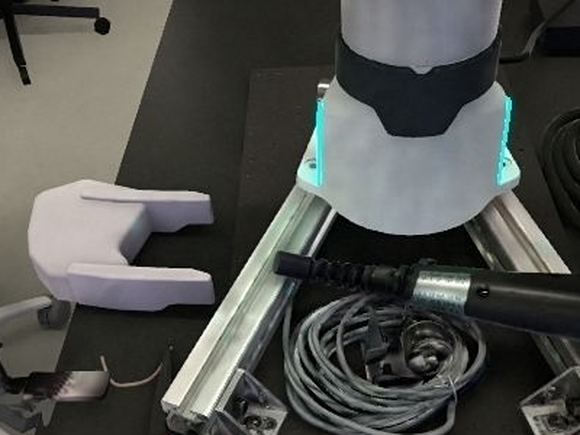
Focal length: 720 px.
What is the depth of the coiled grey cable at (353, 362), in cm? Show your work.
Real size ≈ 14.6 cm
Edges: (282, 350), (476, 385)
Size in pixels = sqrt((476 - 282)^2 + (385 - 350)^2) = 197 px
Distance = focal length * real size / size in pixels = 720 * 14.6 / 197 = 53.4 cm
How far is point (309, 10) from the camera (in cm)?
102.4
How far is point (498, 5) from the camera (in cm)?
47.8
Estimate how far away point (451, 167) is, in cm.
54.4
